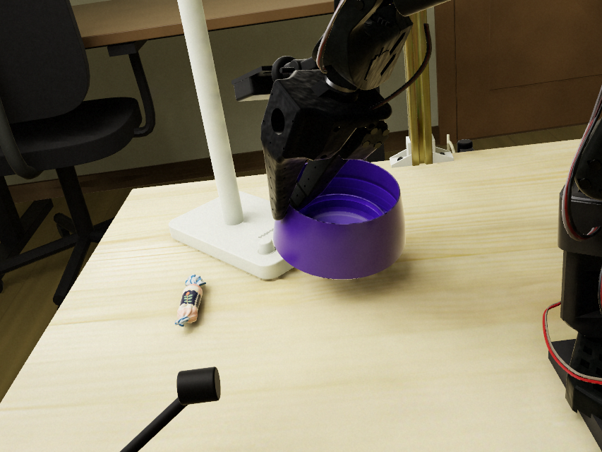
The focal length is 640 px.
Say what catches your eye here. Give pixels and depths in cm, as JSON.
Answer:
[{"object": "candy", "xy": [191, 297], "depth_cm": 44.5}]

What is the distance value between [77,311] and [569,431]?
0.339 metres

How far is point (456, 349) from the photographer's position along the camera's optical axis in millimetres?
380

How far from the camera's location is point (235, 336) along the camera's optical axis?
42.0 cm

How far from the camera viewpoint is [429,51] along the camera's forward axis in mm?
344

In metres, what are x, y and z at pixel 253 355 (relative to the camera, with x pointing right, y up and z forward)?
(-0.030, -0.081, 0.400)

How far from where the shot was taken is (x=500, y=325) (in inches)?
15.52

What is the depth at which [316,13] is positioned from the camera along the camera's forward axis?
1.605m

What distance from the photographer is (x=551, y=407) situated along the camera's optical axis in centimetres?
33.0

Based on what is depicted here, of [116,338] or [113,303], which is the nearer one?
[116,338]

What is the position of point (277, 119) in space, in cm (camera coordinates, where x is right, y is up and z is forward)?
(-1.3, 6.1, 37.1)

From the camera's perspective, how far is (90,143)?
5.482 feet

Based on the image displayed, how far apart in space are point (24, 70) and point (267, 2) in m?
0.643

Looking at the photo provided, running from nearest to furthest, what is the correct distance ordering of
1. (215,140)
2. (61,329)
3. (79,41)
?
(61,329) < (215,140) < (79,41)

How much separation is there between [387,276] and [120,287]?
206 mm

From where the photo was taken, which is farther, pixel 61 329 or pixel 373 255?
pixel 61 329

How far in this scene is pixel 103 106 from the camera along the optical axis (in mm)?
1962

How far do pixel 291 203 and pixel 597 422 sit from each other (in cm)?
22.0
